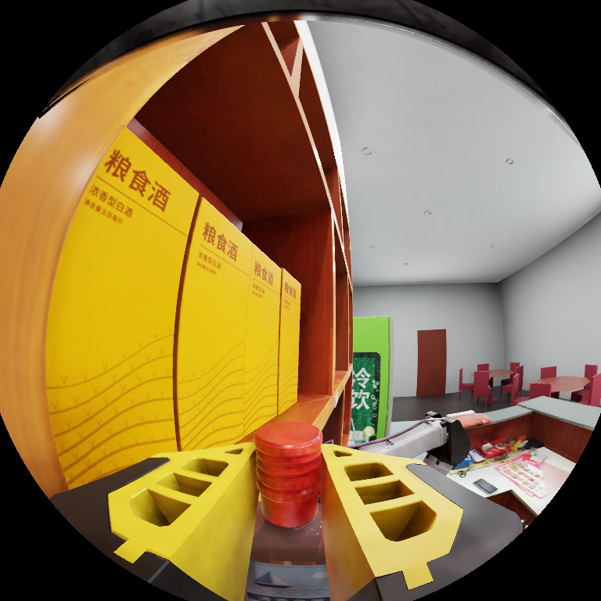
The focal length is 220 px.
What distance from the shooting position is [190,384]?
0.142m

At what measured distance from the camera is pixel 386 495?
3.6 cm

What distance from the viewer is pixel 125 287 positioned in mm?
96

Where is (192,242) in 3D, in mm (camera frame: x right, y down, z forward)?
(-82, -44, 152)

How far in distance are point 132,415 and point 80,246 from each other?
0.312 feet

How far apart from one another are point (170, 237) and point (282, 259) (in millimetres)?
420

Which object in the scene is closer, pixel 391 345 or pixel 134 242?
pixel 134 242

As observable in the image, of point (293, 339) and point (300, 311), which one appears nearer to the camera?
point (293, 339)

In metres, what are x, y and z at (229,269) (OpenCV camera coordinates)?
(-0.068, -0.030, 0.203)

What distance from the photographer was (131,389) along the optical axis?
0.304 ft

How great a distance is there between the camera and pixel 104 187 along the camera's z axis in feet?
0.242

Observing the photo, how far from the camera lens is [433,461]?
0.328 metres

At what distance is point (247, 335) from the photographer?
23.3 centimetres

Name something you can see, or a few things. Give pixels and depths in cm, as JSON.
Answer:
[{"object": "large yellow box", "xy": [261, 293], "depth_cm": 27.1}]

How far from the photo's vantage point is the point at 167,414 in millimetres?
116

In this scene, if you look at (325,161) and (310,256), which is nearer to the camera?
(310,256)

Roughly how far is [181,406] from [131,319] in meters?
0.072

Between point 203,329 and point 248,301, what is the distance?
0.082m
